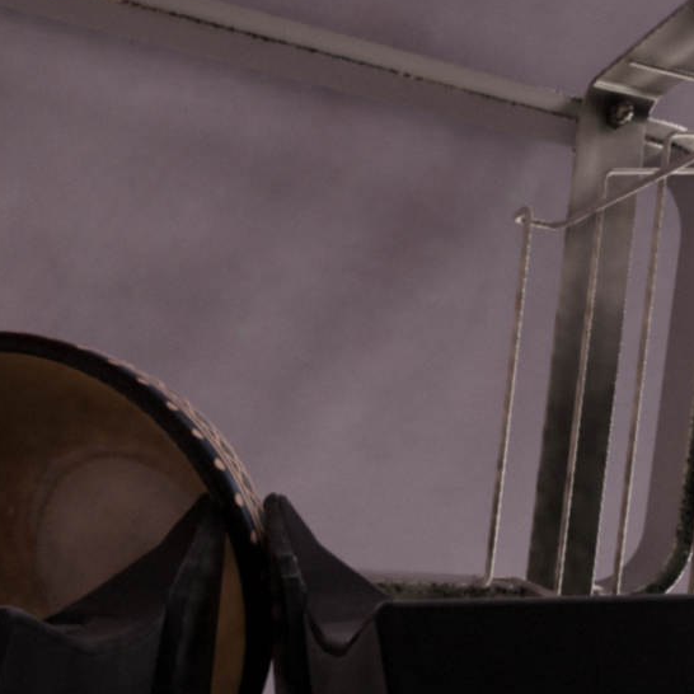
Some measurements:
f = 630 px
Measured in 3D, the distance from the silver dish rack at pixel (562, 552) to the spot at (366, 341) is 15.0 cm.
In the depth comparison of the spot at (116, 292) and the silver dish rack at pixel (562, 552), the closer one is the silver dish rack at pixel (562, 552).
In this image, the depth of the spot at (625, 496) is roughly 20.0 cm.
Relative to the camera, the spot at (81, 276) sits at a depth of 29.2 cm.
